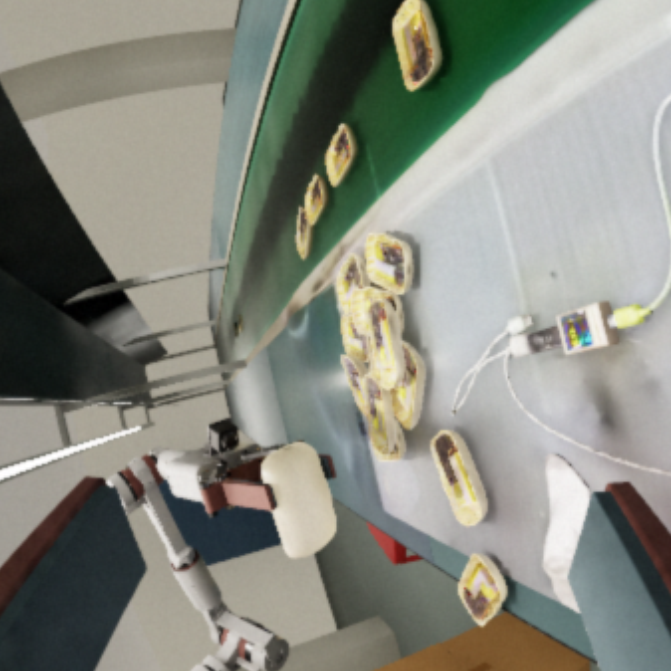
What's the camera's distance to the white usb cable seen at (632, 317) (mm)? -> 220 millimeters
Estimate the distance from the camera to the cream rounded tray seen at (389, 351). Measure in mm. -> 493 millimeters
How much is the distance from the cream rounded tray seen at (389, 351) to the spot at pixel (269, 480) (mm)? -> 202 millimeters
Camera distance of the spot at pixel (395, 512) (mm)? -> 659 millimeters
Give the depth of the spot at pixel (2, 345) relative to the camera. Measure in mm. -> 1323 millimeters
